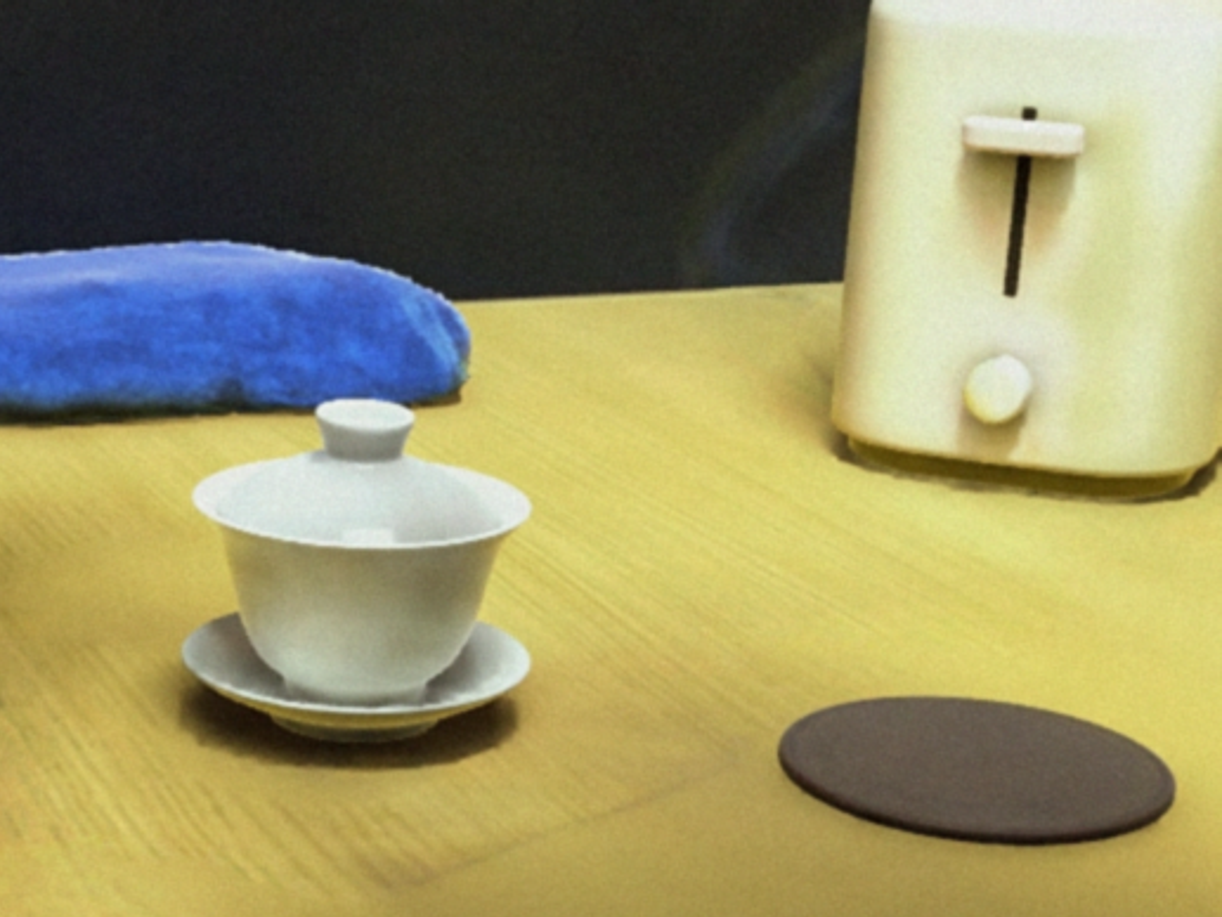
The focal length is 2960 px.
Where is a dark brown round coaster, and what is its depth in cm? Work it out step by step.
Location: (982, 771)
Edge pixels: (777, 748), (1174, 793)
Size in pixels = sqrt((1174 - 777)^2 + (793 - 748)^2) = 400 px
Actual size: about 9.9 cm
Depth = focal length * actual size / size in pixels = 2960 * 9.9 / 400 = 73.3 cm
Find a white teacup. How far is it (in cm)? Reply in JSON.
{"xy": [332, 596], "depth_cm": 73.9}
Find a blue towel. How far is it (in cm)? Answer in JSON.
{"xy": [105, 353], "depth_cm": 107.2}
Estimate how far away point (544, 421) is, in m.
1.096
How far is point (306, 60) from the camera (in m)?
1.241
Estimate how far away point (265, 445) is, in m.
1.052
